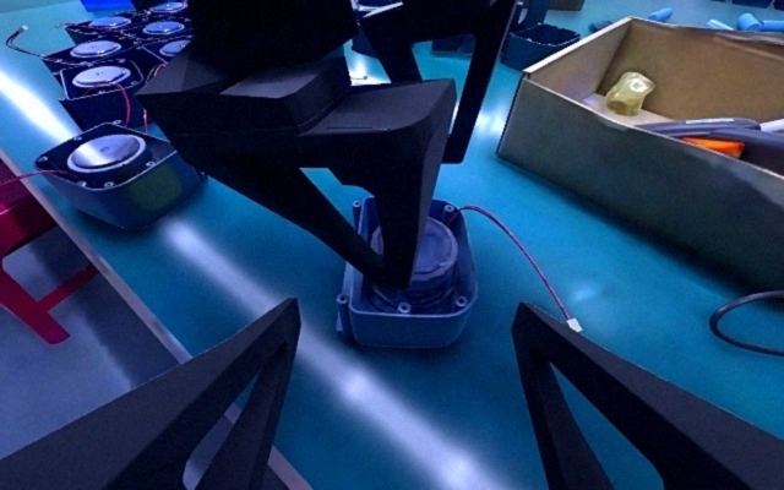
You're looking through the wrist camera. How would you move to aim straight at the dark housing at 373,317, in cm? Return JSON. Count right and up as positive.
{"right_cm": -1.4, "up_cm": -2.0}
Gripper vs the surface at 328,336 in the camera picture: move up or move down to point straight at it? Return JSON.
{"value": "down"}
The gripper needs to line up with the surface at 232,234; what side-to-side move does that take, in cm? Return JSON. Use signs: + is right.
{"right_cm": -11.5}
Please say distance from gripper finger tip until the surface at 663,265. Use cm. Return JSON.
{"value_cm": 19.3}
